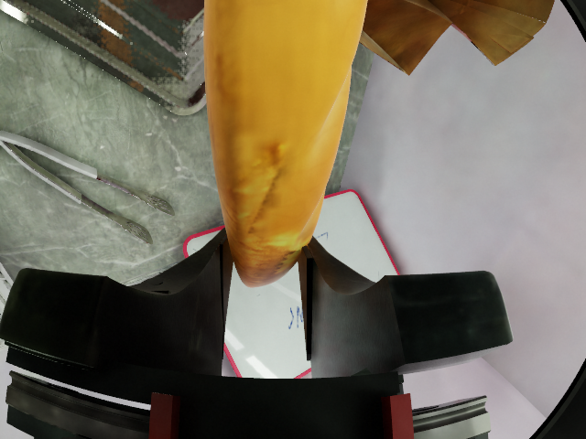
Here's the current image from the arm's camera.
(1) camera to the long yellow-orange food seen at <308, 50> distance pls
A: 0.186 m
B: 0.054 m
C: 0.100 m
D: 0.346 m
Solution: B: 0.054 m
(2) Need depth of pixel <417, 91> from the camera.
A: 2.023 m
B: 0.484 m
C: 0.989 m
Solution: B: 0.484 m
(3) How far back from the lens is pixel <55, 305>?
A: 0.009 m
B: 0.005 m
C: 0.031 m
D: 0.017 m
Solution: C: 0.031 m
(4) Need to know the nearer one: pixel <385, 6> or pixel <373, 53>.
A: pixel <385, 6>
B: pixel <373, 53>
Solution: A: pixel <385, 6>
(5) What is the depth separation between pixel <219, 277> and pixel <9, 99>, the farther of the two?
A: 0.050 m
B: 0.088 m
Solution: B: 0.088 m
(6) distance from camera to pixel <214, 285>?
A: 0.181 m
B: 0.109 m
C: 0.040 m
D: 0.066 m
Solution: B: 0.109 m
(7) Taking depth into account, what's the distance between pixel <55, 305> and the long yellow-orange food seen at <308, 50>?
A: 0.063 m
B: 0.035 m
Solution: A: 0.063 m
